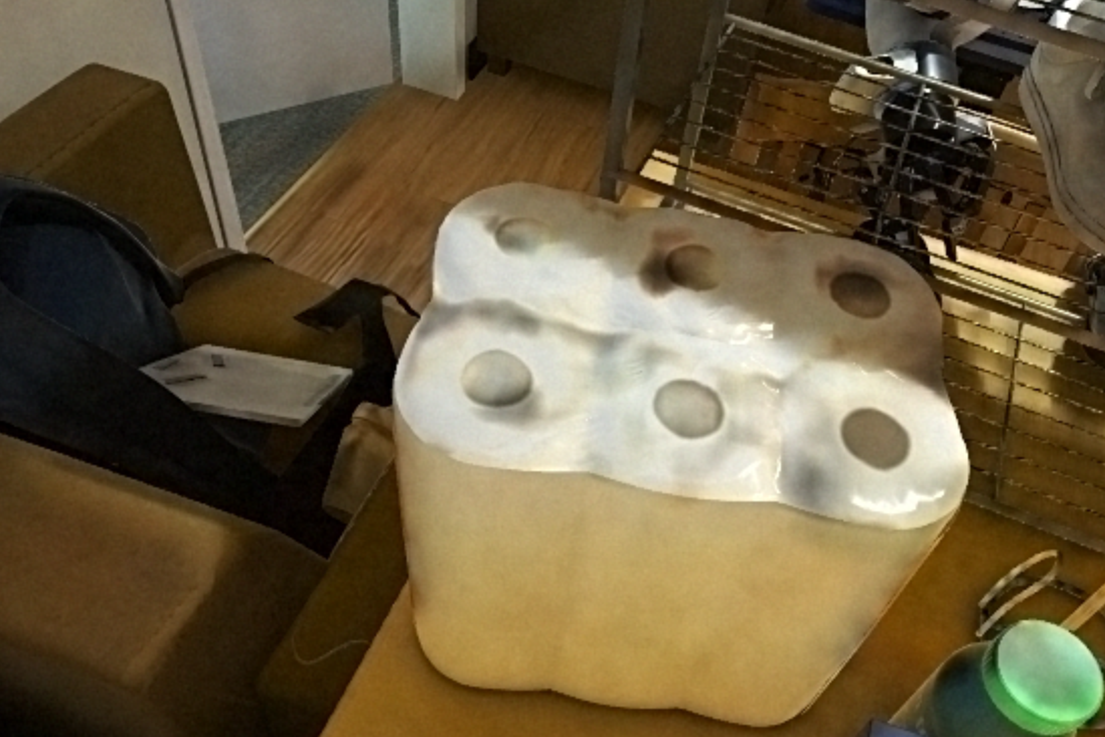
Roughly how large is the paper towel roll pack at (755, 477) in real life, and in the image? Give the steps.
True span ≈ 29.4 cm
Edges: (392, 415), (958, 513)
Apparent span = √((958 - 392)² + (513 - 415)²) = 574 px
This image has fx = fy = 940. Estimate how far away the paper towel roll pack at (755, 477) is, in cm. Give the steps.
Depth = focal length · true span / apparent span = 940 · 29.4 / 574 = 48.1 cm
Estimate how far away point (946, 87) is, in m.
0.880
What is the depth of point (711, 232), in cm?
58.9
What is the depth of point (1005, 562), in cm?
82.3
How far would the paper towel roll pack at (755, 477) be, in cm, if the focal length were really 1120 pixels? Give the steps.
Depth = focal length · true span / apparent span = 1120 · 29.4 / 574 = 57.4 cm
